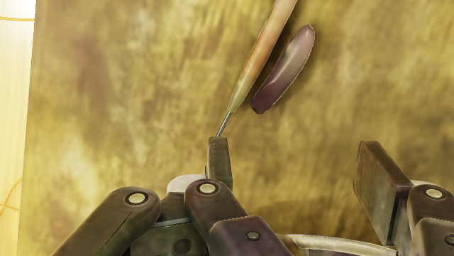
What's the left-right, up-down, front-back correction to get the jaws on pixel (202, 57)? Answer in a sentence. To touch pixel (202, 57), the robot must shift its gripper 1.4 inches to the left, 0.9 inches up and 2.9 inches forward.
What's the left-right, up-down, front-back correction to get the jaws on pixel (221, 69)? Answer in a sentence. To touch pixel (221, 69), the robot must shift its gripper 1.0 inches to the left, 0.7 inches up and 2.8 inches forward.
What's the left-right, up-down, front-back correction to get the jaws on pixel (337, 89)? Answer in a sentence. To touch pixel (337, 89), the robot must shift its gripper 1.4 inches to the right, 0.3 inches up and 2.7 inches forward.
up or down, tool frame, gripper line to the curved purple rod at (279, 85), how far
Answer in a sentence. In the eye-in-hand camera, the up/down gap between the gripper's aim and the curved purple rod at (279, 85) is 0.5 inches up.
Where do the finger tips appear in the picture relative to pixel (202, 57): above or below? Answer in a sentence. In the picture, the finger tips are below pixel (202, 57).
